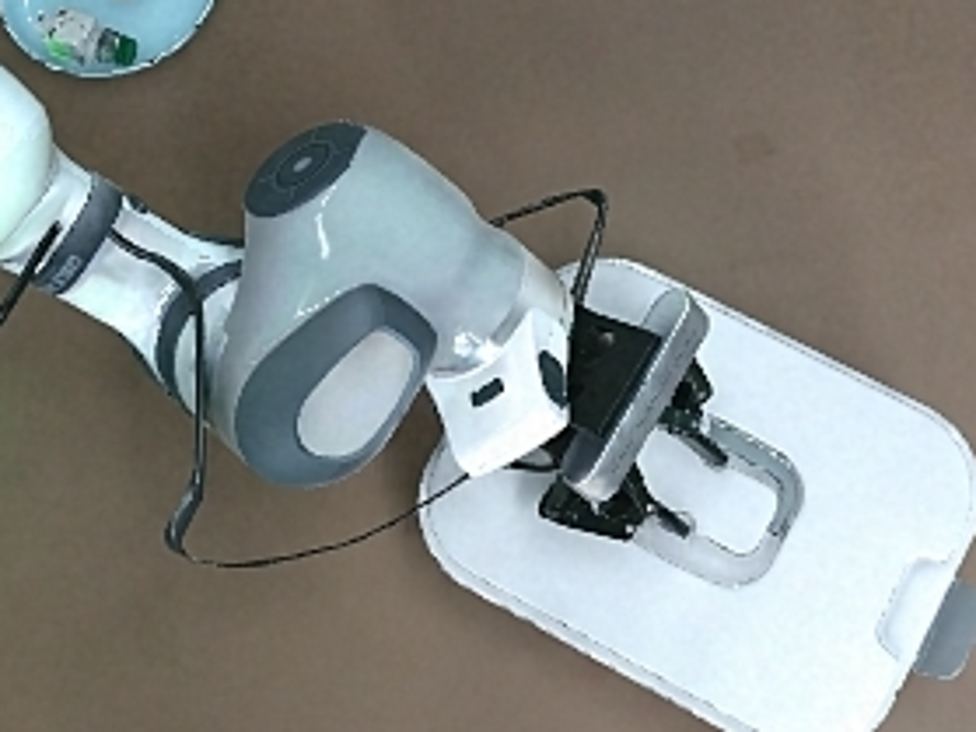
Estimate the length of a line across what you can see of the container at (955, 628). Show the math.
Actual size ~ 6.1 cm
Edge pixels: (933, 675), (974, 588)
Size in pixels = sqrt((974 - 933)**2 + (675 - 588)**2) = 96 px
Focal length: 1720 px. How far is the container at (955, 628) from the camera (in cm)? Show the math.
Depth = focal length * actual size / size in pixels = 1720 * 6.1 / 96 = 109.3 cm
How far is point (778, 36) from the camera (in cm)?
137.7
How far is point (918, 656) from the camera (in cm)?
107.9
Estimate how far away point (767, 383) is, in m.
1.114
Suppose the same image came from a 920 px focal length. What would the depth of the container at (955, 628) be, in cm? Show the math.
Depth = focal length * actual size / size in pixels = 920 * 6.1 / 96 = 58.5 cm
